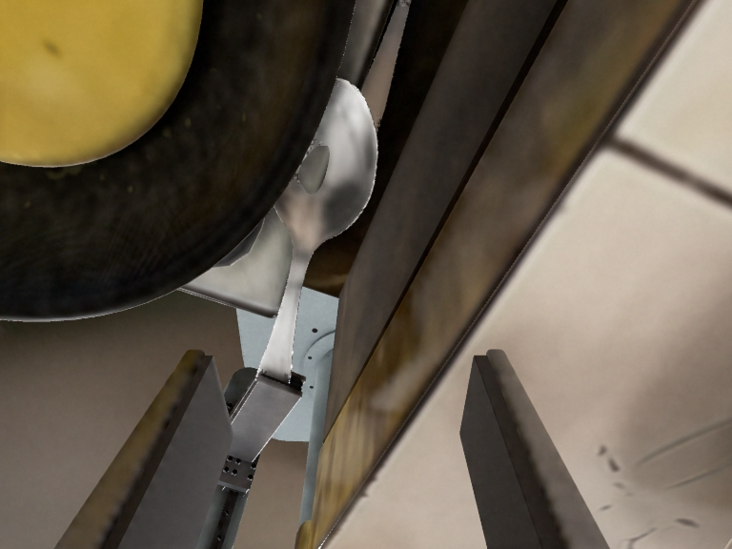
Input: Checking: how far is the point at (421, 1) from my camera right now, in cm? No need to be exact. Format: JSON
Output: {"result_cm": 25}
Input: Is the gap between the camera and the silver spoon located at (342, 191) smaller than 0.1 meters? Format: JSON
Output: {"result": false}
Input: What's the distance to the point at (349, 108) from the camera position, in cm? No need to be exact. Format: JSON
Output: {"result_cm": 17}
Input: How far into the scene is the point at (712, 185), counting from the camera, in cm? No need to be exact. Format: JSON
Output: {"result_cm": 9}
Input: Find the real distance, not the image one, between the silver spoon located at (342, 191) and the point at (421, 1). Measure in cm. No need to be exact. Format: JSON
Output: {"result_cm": 16}
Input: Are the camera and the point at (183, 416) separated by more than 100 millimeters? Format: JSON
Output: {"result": false}
